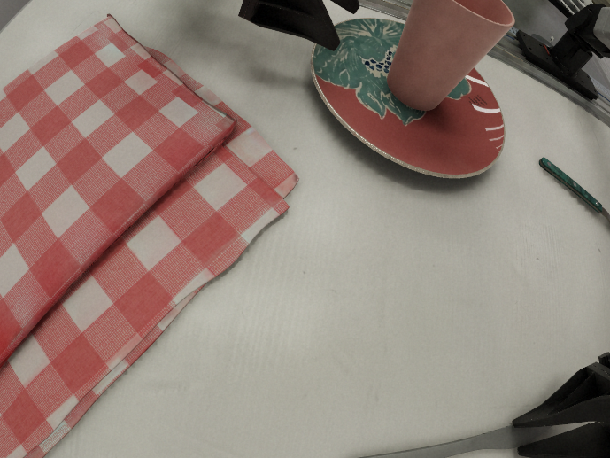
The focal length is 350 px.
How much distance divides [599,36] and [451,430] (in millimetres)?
553

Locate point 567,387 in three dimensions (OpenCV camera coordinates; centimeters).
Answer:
(21.8, 13.2, 20.9)

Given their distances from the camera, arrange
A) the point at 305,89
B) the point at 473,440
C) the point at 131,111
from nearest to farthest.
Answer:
the point at 473,440 → the point at 131,111 → the point at 305,89

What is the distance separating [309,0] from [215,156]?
145 mm

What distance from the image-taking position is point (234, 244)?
23.5 centimetres

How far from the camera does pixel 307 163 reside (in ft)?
0.910

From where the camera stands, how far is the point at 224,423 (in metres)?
0.195

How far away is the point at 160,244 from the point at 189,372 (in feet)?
0.291

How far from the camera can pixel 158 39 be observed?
304mm

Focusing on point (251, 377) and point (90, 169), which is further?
point (90, 169)

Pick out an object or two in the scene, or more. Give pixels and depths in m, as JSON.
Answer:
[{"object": "fork", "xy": [585, 195], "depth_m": 0.332}, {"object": "pink cup", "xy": [443, 54], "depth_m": 0.243}]

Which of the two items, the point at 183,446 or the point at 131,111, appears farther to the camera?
the point at 131,111

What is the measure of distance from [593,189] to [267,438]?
490 mm

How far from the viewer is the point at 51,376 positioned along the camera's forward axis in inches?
6.86

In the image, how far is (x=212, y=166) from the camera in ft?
0.834

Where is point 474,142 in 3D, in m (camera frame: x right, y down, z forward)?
(0.171, -0.086, 0.312)

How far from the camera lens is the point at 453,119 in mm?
326

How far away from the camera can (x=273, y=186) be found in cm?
26.0
